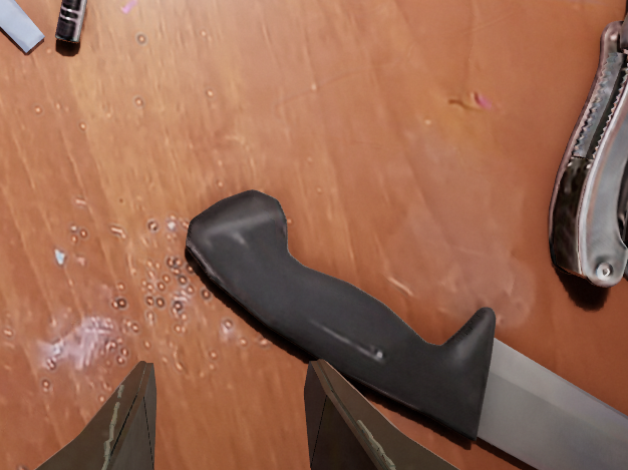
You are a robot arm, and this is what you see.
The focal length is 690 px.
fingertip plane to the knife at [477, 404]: 67 mm
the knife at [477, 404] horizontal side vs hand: right
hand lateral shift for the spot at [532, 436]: right by 123 mm
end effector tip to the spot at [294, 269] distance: 129 mm
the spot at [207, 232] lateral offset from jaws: left by 5 mm
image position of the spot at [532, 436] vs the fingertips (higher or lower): lower
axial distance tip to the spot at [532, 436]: 65 mm
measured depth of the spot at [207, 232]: 247 mm
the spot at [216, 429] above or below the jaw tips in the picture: below
